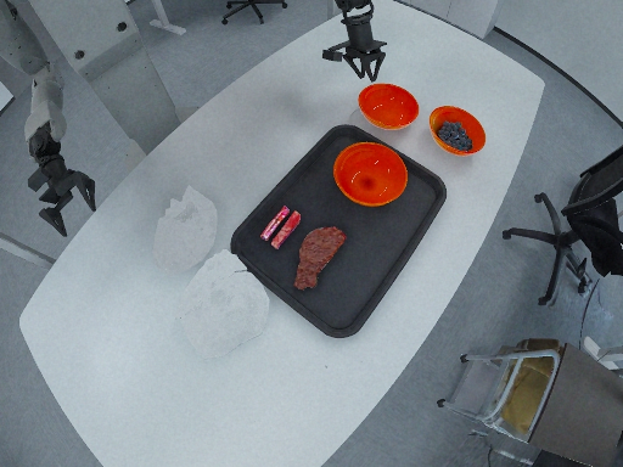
Which of the red strip located at x=280, y=237 or pixel x=107, y=191 is the shorter distance from the camera? -> red strip located at x=280, y=237
Depth to the translucent jagged shell located at x=175, y=232, please. (in m) Just the number. -> 0.559
Next, the distance between the translucent jagged shell located at x=175, y=232 and the red strip located at x=280, y=237. (in m) Just the number. -> 0.212
If I'm looking through this camera, how far away is pixel x=229, y=378, in m? Just the number. -> 0.514
Order pixel x=45, y=341 and pixel x=449, y=366 by distance to the camera: which is closest? -> pixel x=45, y=341
